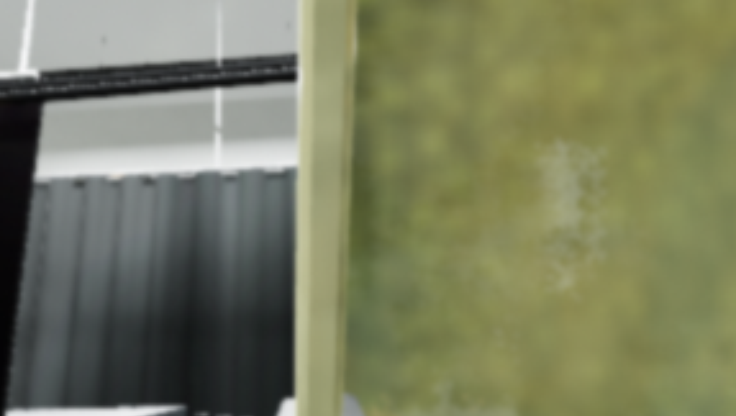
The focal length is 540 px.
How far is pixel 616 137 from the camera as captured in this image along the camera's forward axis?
0.464 ft

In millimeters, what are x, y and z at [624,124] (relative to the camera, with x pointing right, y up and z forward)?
(61, 20, 141)

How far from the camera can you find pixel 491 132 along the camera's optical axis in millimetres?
135

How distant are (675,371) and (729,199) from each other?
50 millimetres

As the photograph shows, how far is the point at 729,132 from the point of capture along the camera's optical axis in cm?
14.7

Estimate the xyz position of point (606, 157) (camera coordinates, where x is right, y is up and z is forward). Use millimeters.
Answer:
(57, 12, 143)

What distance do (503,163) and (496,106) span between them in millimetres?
14

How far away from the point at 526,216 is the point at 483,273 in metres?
0.02

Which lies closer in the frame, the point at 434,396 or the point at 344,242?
the point at 344,242

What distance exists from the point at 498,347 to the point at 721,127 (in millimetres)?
77

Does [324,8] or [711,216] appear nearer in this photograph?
[324,8]

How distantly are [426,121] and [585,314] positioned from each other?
2.73 inches

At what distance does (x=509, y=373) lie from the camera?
15.6 centimetres

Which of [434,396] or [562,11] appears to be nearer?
[562,11]

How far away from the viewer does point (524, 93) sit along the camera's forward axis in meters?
0.13

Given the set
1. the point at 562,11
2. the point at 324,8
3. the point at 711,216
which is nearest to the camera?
the point at 324,8

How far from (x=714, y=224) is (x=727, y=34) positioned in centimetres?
4.7

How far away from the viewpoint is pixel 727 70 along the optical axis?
14.2 cm

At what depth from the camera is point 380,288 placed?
141mm

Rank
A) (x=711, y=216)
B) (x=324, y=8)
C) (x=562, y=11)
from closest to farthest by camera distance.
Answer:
(x=324, y=8) < (x=562, y=11) < (x=711, y=216)

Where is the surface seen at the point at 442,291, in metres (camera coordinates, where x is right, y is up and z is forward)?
(0.018, -0.021, 0.145)

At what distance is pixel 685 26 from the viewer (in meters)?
0.14

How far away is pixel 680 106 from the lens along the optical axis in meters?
0.14
